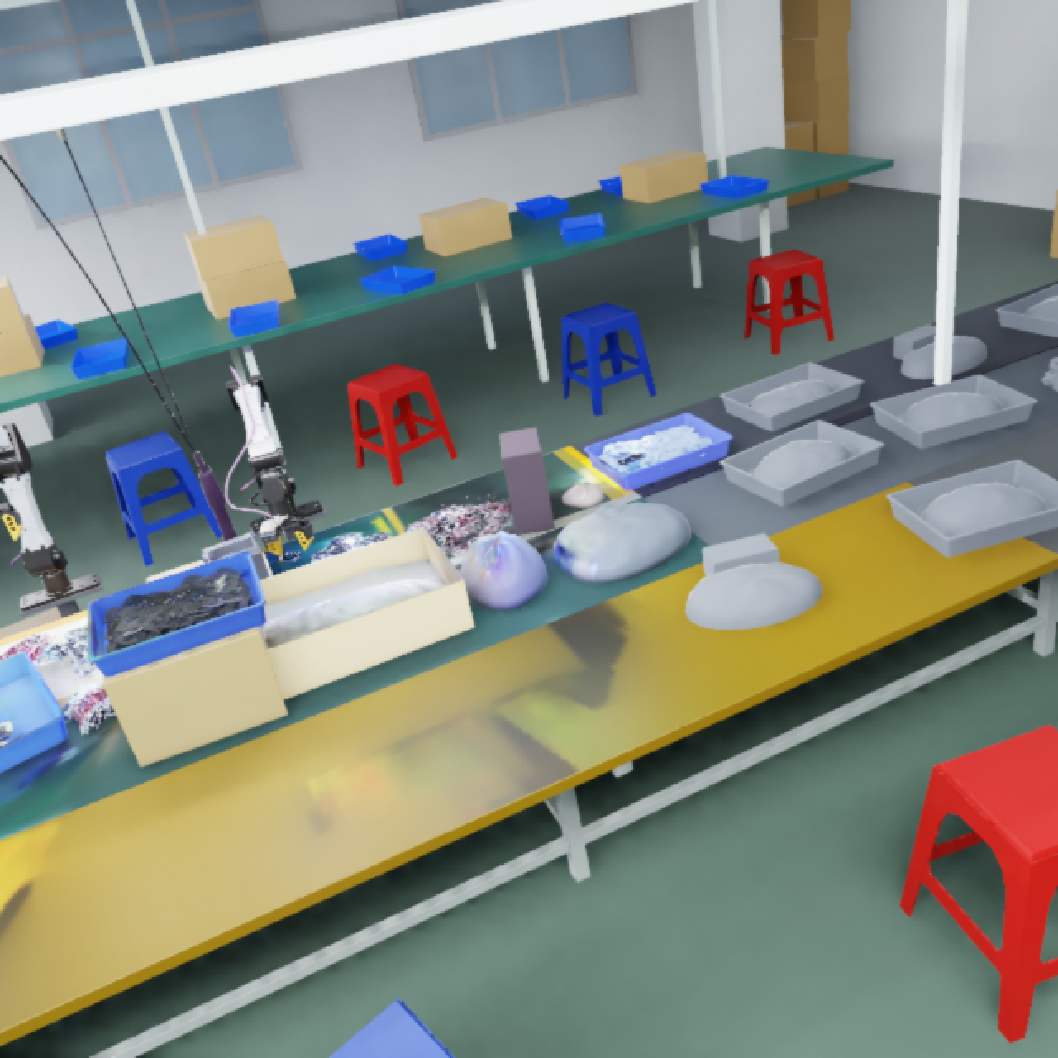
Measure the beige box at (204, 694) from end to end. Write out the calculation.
Real size: about 30.0 cm
Opposite edges: (120, 722), (274, 672)
Size in pixels = sqrt((274 - 120)^2 + (722 - 672)^2) = 162 px
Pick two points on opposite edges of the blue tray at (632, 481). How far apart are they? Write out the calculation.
Real size: about 36.2 cm
Opposite edges: (600, 471), (720, 429)
Size in pixels = sqrt((720 - 600)^2 + (471 - 429)^2) = 127 px
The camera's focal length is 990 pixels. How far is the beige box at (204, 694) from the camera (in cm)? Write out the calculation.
Depth = focal length * real size / size in pixels = 990 * 30.0 / 162 = 183.3 cm
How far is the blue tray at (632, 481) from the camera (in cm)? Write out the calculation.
Depth = focal length * real size / size in pixels = 990 * 36.2 / 127 = 282.2 cm
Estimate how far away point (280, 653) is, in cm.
204.8
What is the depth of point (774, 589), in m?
2.061
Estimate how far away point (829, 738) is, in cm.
278.9
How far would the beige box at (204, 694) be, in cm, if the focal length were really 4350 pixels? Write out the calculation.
Depth = focal length * real size / size in pixels = 4350 * 30.0 / 162 = 805.6 cm
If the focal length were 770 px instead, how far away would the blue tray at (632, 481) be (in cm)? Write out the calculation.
Depth = focal length * real size / size in pixels = 770 * 36.2 / 127 = 219.5 cm
